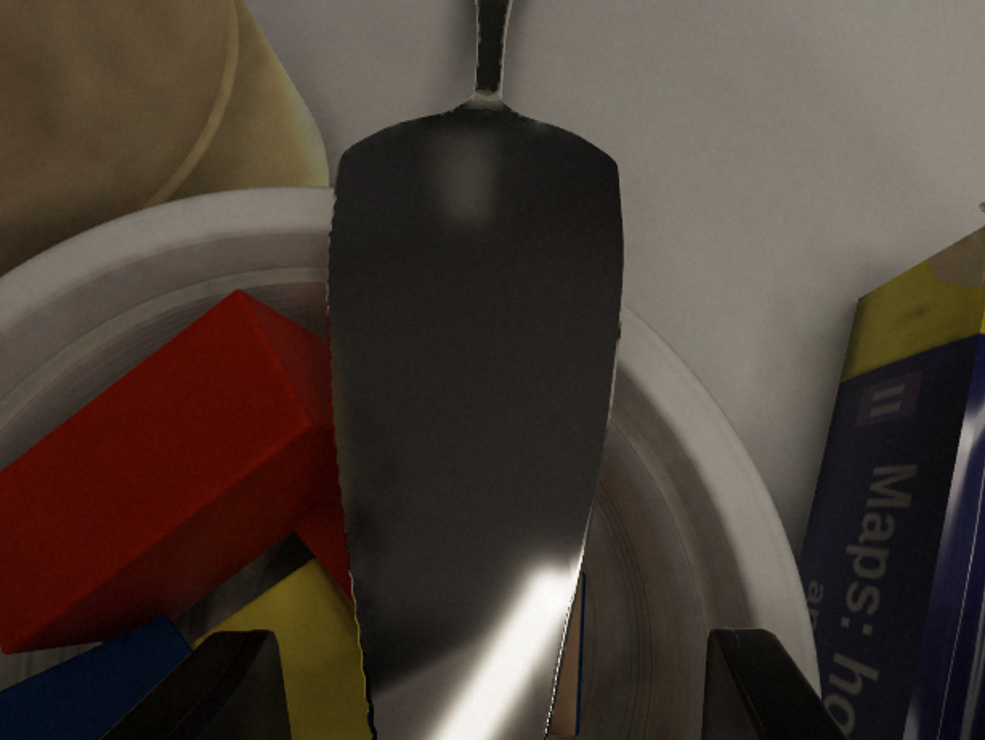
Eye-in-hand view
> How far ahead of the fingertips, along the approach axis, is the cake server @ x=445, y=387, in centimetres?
1.9
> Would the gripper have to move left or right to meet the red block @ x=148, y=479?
left
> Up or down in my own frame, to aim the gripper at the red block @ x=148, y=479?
up
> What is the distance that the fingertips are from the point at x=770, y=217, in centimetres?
14.2
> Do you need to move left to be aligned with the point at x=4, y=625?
yes
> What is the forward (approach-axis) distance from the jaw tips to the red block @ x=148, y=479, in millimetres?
24
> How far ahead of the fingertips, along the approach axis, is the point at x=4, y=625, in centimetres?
2.0
